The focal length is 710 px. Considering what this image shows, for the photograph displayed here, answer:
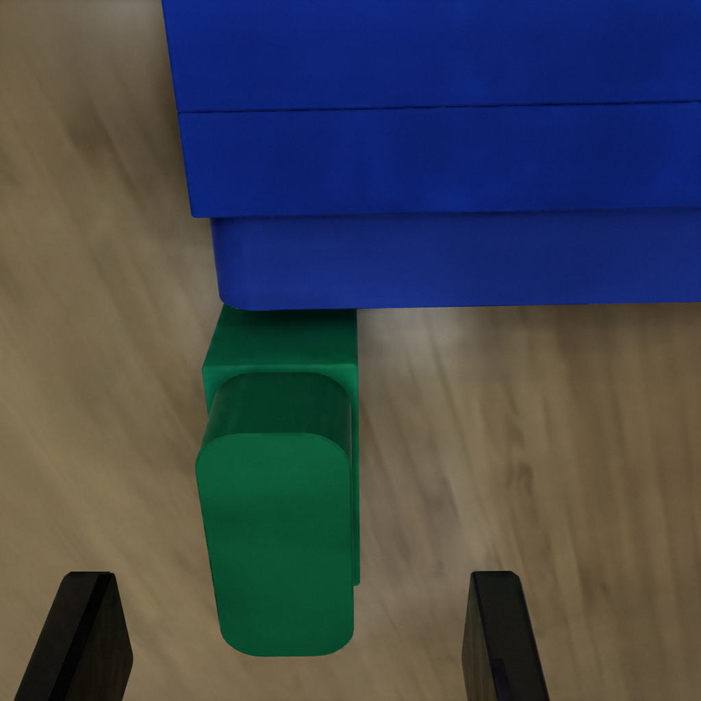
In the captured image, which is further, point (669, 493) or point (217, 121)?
point (669, 493)

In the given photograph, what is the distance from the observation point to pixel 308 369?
0.139 m

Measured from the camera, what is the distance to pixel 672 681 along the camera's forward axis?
25.0 centimetres

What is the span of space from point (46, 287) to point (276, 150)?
80mm

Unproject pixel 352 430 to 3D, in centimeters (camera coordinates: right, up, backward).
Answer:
(0.1, -1.7, -14.7)

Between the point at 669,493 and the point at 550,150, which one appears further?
the point at 669,493

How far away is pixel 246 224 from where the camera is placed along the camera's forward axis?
13.2 cm

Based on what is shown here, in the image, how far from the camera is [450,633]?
237 millimetres

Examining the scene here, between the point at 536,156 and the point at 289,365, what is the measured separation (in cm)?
6.0

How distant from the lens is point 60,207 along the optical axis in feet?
0.531

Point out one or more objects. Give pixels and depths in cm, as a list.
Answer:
- green block (265, 448): 12.3 cm
- blue block (511, 224): 13.3 cm

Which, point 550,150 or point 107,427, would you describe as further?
point 107,427

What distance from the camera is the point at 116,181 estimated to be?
15.9cm

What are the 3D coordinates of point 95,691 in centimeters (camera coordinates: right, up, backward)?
(-3.7, -4.9, -10.2)

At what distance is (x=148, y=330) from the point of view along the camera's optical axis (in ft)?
0.584

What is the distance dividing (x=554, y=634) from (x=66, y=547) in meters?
0.161

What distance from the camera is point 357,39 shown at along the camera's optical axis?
0.378 ft

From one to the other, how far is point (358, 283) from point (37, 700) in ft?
0.283
